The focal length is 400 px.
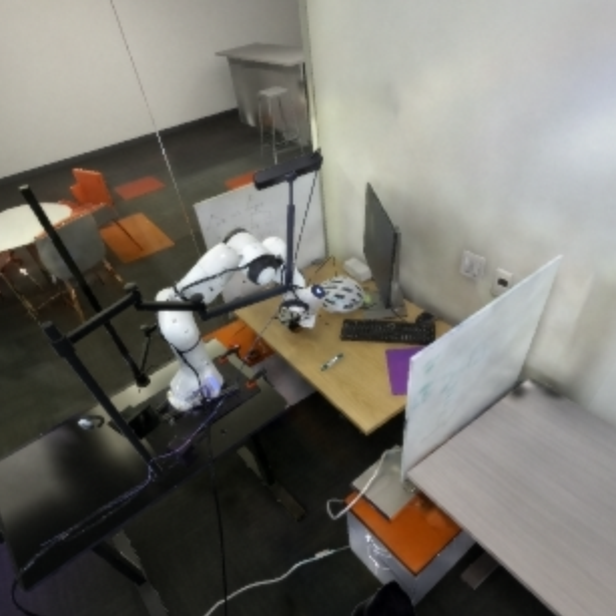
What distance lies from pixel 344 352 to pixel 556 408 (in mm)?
922

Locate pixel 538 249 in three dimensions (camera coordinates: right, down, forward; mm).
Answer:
(851, -165, 1545)

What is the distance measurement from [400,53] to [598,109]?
802mm

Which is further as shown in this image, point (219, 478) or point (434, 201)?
point (219, 478)

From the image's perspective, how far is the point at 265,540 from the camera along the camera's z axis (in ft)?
6.20

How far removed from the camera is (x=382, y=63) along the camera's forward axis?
1.90 m

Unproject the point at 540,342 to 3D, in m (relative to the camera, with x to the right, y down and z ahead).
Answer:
(0.969, 0.182, 1.647)

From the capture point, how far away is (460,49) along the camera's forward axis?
1591 mm

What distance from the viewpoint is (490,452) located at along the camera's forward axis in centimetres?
139.7

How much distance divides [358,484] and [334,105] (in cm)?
179.9

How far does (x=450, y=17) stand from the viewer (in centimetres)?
159.0

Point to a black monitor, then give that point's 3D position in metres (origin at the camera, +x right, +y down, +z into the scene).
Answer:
(382, 247), at (0.331, -0.202, 1.861)

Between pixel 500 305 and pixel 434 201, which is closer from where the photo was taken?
pixel 500 305

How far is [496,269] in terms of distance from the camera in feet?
5.60

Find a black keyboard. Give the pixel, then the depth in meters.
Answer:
(408, 336), 1.902 meters

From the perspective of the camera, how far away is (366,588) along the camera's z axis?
1631 millimetres

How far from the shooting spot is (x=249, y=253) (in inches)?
54.86

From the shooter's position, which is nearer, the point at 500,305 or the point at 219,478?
the point at 500,305

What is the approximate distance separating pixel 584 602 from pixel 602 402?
79.2 cm
